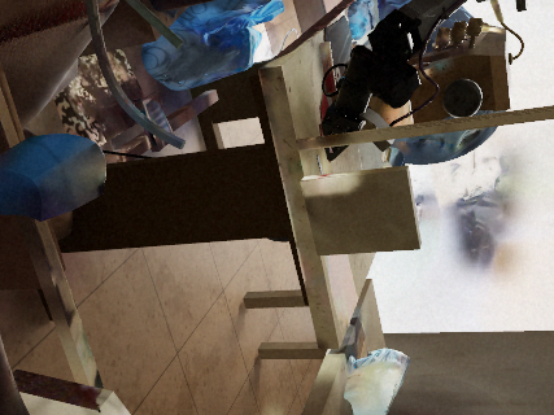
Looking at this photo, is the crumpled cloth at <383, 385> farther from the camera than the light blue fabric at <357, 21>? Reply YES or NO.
YES.
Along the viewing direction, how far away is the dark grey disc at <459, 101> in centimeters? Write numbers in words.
One hundred twenty-eight centimetres.
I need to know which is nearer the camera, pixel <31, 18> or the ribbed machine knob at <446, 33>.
Pixel <31, 18>.
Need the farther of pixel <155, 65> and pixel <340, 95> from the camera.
Pixel <155, 65>.
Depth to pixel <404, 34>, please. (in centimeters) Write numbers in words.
One hundred twelve centimetres.
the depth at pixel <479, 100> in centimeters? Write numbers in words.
One hundred twenty-seven centimetres.
